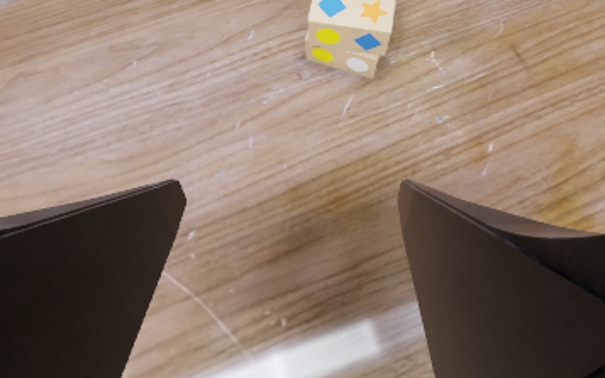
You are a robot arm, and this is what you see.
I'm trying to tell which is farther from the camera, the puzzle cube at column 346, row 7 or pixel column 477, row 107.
Pixel column 477, row 107.
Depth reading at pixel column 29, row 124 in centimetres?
About 26.2cm.
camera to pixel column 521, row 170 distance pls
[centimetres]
About 23.8cm.
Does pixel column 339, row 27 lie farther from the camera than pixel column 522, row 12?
No.
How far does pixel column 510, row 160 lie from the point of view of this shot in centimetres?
About 24.0cm.
